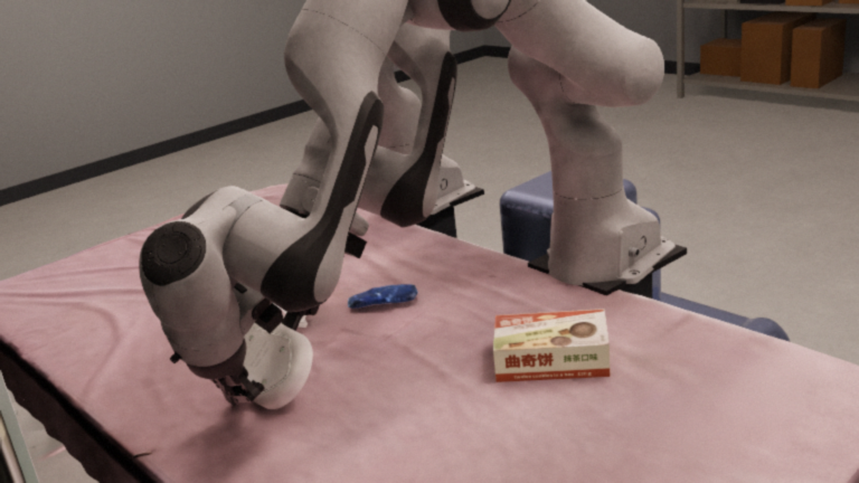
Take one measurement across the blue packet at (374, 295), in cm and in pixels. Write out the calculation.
Actual span ≈ 11.2 cm
Edges: (348, 299), (417, 291)
Span in pixels = √((417 − 348)² + (299 − 291)²) = 69 px
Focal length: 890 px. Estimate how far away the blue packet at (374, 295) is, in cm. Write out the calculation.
Distance = focal length × actual span / span in pixels = 890 × 11.2 / 69 = 144.5 cm
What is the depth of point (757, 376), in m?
1.12
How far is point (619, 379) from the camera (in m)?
1.15
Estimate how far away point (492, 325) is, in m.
1.32
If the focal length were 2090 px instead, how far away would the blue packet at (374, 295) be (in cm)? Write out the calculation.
Distance = focal length × actual span / span in pixels = 2090 × 11.2 / 69 = 339.2 cm
